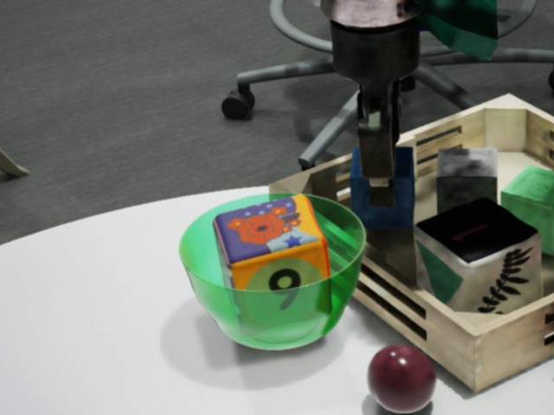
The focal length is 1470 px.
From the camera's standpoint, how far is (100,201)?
115.58 inches

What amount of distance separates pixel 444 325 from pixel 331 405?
108mm

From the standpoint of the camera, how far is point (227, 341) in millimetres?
1223

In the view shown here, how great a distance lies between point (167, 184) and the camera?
9.756ft

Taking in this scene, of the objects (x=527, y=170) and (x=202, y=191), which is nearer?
(x=527, y=170)

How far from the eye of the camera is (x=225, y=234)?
1.186m

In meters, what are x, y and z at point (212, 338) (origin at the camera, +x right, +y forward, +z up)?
(-0.054, 1.228, -0.109)

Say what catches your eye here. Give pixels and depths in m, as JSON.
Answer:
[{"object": "dark purple plum", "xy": [397, 368], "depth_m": 1.100}]

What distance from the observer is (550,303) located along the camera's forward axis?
1.144 m

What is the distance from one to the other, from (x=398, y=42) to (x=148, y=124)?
6.688 ft

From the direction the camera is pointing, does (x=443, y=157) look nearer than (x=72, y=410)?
No

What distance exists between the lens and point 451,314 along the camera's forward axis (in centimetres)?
114.0

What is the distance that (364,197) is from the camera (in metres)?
1.300

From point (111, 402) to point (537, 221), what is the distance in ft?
1.324

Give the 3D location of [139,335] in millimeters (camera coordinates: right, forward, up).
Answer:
(-116, 1241, -108)

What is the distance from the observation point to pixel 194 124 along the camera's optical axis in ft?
10.465

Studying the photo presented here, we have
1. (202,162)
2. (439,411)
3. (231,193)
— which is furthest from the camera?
(202,162)

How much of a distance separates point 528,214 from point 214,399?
33.2 centimetres
